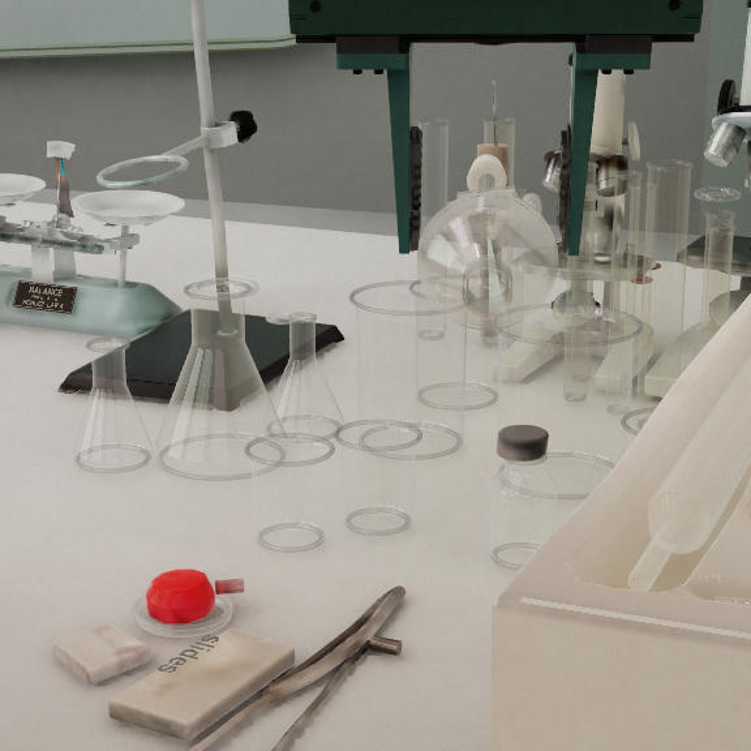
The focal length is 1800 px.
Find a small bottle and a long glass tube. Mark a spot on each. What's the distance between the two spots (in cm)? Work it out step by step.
Small bottle: at (527, 498), depth: about 92.5 cm
Long glass tube: at (690, 526), depth: about 62.3 cm
Difference in the image plane: about 1.9 cm
Depth difference = 92.5 - 62.3 = 30.2 cm
Total distance = sqrt(difference in the image plane^2 + depth difference^2) = sqrt(1.9^2 + 30.2^2) = 30.3 cm
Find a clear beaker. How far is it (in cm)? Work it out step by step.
Pixel: (380, 483)
Opposite edges: (378, 419), (378, 535)
Size in pixels = 535 - 419 = 116 px
True size: about 6.7 cm
Depth = focal length * true size / size in pixels = 1800 * 6.7 / 116 = 104.0 cm
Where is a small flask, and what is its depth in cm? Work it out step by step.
Pixel: (112, 440)
Opposite edges: (112, 338), (112, 473)
Size in pixels = 473 - 338 = 135 px
True size: about 8.3 cm
Depth = focal length * true size / size in pixels = 1800 * 8.3 / 135 = 110.7 cm
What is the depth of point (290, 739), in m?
0.774
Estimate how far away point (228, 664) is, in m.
0.820
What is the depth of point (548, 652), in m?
0.533
